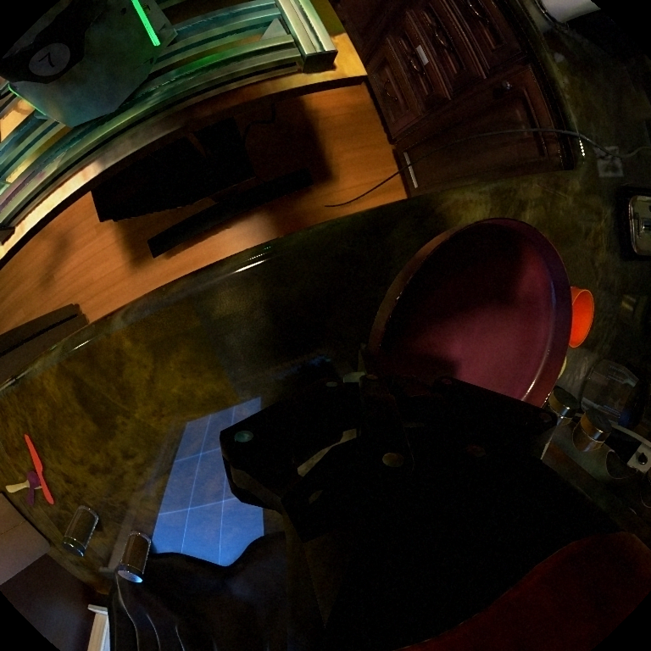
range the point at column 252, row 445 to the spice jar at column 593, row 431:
0.340 meters.
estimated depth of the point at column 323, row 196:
1.122 meters.
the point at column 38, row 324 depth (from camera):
0.697 meters.
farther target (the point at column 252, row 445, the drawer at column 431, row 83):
The drawer at column 431, row 83.
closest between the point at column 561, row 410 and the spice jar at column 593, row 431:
The spice jar at column 593, row 431.
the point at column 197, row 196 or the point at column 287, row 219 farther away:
The point at column 287, row 219.
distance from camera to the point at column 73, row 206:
0.883 meters.
